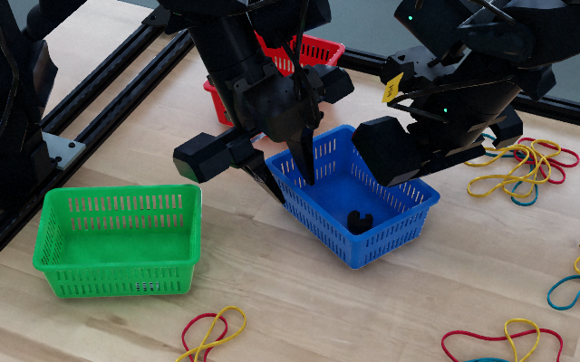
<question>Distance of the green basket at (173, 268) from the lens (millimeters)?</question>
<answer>981 mm</answer>
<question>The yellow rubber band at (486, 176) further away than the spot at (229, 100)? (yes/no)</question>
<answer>yes</answer>
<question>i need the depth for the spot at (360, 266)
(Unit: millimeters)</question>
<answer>1040 mm</answer>
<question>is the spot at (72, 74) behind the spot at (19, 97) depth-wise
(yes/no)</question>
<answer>yes</answer>
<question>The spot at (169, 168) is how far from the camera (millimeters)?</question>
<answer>1168 mm</answer>
